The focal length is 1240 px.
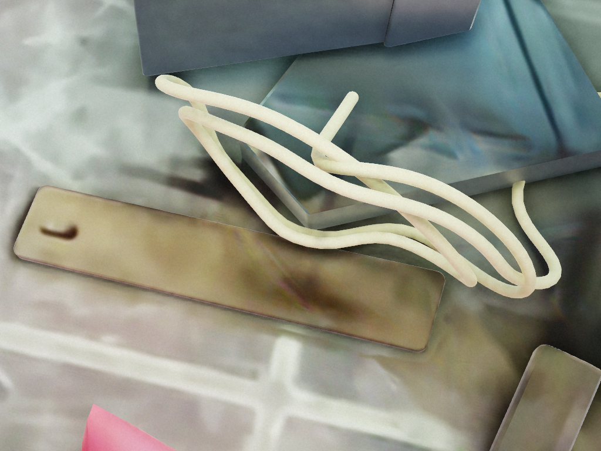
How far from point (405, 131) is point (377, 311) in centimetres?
5.3

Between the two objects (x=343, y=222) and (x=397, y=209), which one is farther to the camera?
(x=343, y=222)

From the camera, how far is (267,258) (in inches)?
14.42

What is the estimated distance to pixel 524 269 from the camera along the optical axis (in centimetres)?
32.2

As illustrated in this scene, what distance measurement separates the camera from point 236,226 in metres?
0.369

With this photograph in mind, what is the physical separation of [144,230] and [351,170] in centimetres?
9.6

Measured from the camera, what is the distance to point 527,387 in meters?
0.334

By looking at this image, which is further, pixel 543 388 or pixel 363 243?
pixel 363 243

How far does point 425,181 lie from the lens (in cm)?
29.7

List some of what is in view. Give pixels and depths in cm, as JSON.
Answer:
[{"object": "cream cord", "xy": [383, 234], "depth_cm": 36.1}, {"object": "brown flat bar", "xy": [128, 249], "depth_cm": 36.7}]

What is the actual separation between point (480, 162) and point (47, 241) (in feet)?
0.425

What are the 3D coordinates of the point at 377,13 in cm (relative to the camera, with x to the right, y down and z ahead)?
(2.1, -5.8, 34.0)

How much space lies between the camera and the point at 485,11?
1.205 feet

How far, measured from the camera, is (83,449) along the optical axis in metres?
0.238

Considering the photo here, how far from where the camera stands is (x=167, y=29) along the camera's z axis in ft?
1.136

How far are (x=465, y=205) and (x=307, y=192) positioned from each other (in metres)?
0.063

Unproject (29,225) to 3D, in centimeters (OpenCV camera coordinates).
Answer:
(-8.1, 0.0, 37.0)

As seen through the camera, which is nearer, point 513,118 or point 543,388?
point 543,388
